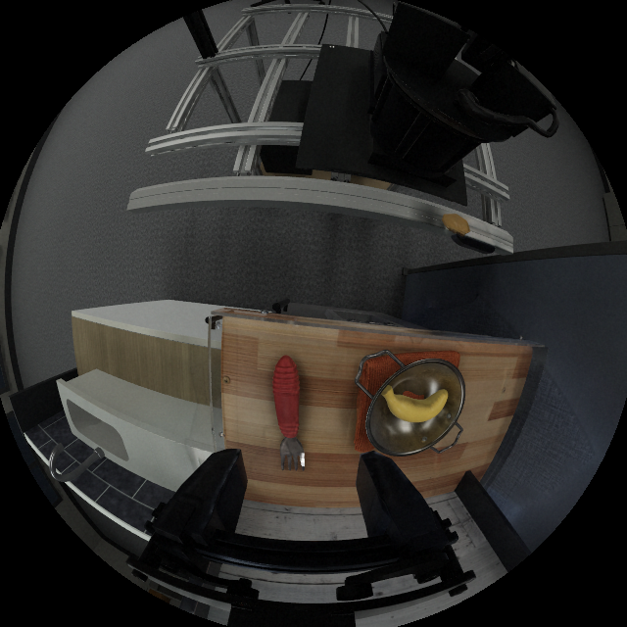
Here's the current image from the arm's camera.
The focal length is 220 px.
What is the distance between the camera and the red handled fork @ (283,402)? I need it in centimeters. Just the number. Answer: 18.1
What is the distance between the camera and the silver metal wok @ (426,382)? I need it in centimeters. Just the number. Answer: 18.7
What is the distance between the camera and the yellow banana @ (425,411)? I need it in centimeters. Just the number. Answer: 16.8
